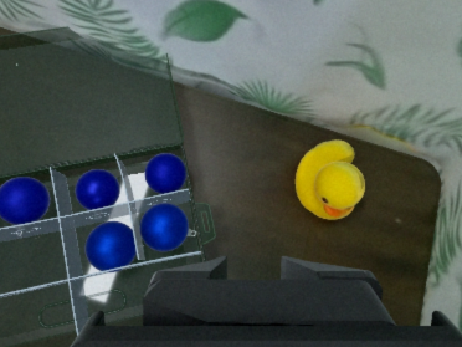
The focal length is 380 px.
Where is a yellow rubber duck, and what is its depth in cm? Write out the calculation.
Position in the image: (314, 178)
Edge pixels: (316, 146), (341, 217)
Apparent size = sqrt((341 - 316)^2 + (217 - 146)^2) = 75 px
Actual size ≈ 9.2 cm
Distance = focal length * actual size / apparent size = 380 * 9.2 / 75 = 46.6 cm
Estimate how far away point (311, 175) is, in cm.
46.4
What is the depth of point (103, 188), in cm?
43.2
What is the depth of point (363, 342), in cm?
9.3
